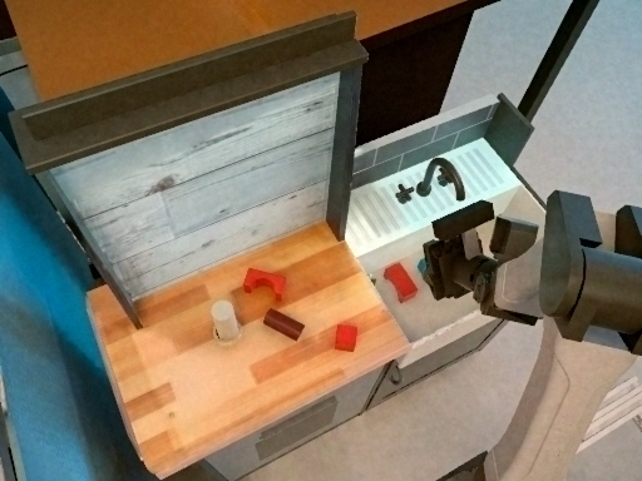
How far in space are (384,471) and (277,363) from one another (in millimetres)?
592

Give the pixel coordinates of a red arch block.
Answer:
[261, 279]

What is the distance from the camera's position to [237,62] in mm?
522

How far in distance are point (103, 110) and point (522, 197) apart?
729 mm

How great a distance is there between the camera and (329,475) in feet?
3.92

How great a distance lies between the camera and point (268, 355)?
77.2 centimetres

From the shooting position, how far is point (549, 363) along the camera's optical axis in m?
0.46

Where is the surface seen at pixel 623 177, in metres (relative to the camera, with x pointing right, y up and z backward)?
(0.936, 0.196, -1.659)

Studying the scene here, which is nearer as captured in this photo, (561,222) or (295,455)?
(561,222)

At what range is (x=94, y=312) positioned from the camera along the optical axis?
0.79 meters

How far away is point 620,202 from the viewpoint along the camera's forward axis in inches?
63.38

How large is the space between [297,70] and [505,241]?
0.36m

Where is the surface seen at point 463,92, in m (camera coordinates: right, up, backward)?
(0.480, 0.501, -1.808)

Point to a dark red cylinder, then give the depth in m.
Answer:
(271, 321), 0.772 m

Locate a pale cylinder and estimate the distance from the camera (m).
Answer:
(221, 316), 0.703 m

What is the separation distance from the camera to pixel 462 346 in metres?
1.15

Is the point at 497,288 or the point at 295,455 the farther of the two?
the point at 295,455

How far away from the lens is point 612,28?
2.01m

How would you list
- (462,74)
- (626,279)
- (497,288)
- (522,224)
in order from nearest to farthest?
(626,279)
(497,288)
(522,224)
(462,74)

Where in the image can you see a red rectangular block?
(403,277)

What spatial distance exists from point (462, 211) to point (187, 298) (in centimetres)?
42.8

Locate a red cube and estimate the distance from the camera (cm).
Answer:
(344, 338), 75.7 cm
